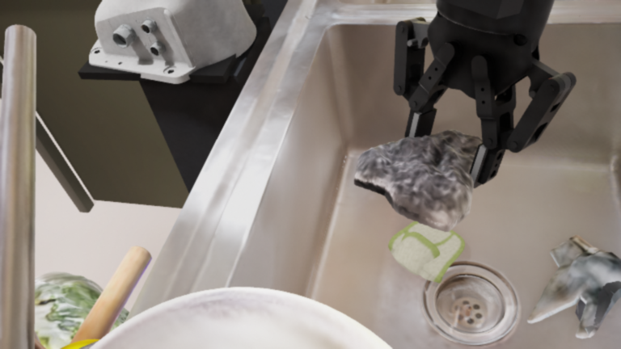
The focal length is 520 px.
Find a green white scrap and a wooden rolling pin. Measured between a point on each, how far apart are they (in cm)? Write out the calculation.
Green white scrap: pixel (424, 250), depth ~ 67.2 cm
Wooden rolling pin: pixel (116, 295), depth ~ 67.9 cm
Offset in the image plane ~ 40.5 cm
Depth offset = 67.9 - 67.2 = 0.7 cm
Total distance = sqrt(offset in the image plane**2 + depth offset**2) = sqrt(40.5**2 + 0.7**2) = 40.5 cm
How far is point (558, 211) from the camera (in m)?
0.718
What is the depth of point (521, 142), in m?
0.360
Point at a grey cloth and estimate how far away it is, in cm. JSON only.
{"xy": [582, 283], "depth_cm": 60.7}
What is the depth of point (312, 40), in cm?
66.5
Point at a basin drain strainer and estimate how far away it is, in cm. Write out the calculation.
Position in the image: (469, 308)
Edge pixels: (435, 305), (504, 305)
Apparent span = 504 - 435 = 69 px
Actual span ~ 8.4 cm
Depth = focal length * actual span / apparent span = 520 * 8.4 / 69 = 63.3 cm
